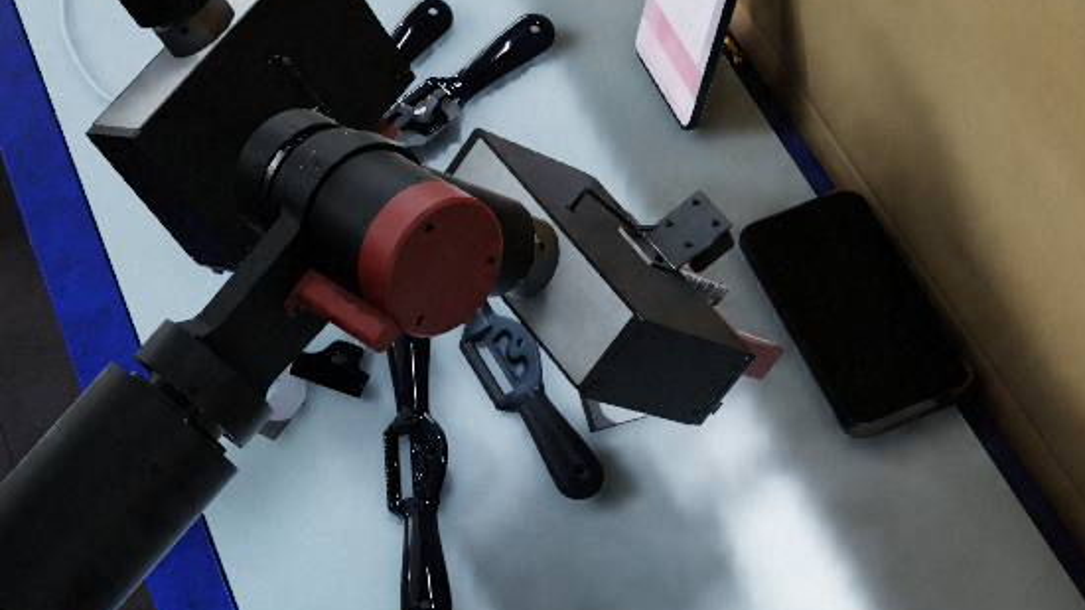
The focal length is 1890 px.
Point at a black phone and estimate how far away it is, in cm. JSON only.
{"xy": [874, 385], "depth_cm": 97.7}
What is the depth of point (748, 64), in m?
1.126
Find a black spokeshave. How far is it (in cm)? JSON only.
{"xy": [511, 52], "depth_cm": 113.0}
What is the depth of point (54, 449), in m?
0.659
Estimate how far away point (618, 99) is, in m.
1.119
